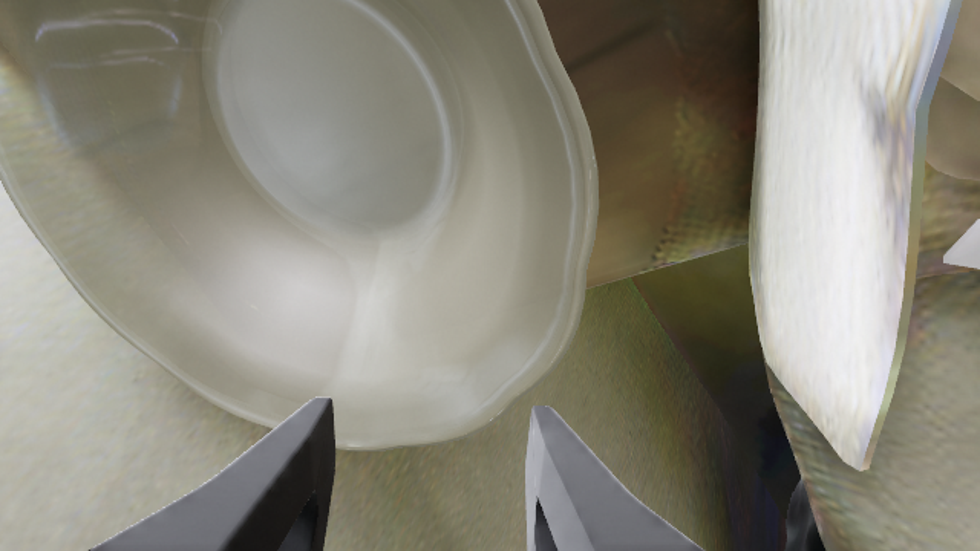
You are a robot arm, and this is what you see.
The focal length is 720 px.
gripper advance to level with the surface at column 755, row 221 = 4 in
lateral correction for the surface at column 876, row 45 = right
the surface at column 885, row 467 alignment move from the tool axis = right 4 in / down 2 in
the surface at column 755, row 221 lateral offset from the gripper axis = right 3 in
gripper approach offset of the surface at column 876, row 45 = 2 in
